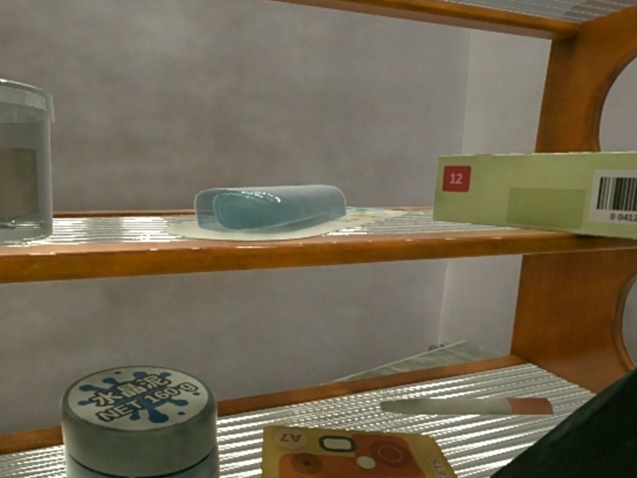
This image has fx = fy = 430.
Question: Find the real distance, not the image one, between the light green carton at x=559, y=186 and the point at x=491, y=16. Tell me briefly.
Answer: About 169mm, straight-line.

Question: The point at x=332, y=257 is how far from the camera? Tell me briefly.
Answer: Roughly 153mm.

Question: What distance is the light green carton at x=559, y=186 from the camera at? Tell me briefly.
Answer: 205mm.

